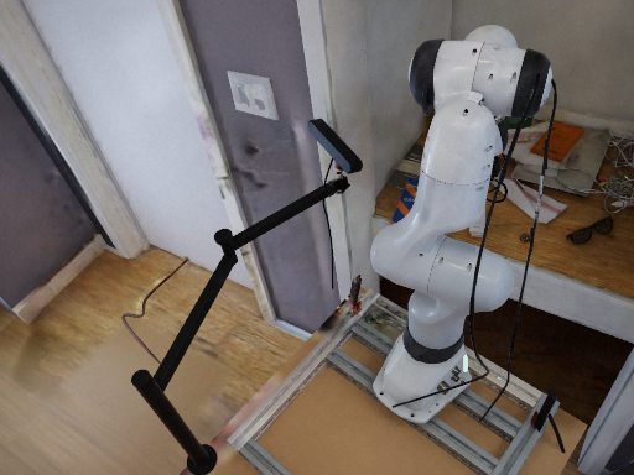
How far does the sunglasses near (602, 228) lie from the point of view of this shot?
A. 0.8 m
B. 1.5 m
B
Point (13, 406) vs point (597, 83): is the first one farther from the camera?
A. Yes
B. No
A
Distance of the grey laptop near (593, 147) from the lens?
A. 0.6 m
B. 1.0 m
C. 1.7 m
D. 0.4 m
C
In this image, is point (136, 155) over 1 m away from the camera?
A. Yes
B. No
A
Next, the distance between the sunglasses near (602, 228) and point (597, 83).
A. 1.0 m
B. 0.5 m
B
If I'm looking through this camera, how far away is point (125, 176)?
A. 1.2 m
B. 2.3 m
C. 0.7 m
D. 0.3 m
B
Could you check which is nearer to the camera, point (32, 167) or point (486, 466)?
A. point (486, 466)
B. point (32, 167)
A
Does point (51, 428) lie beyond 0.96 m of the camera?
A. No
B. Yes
B
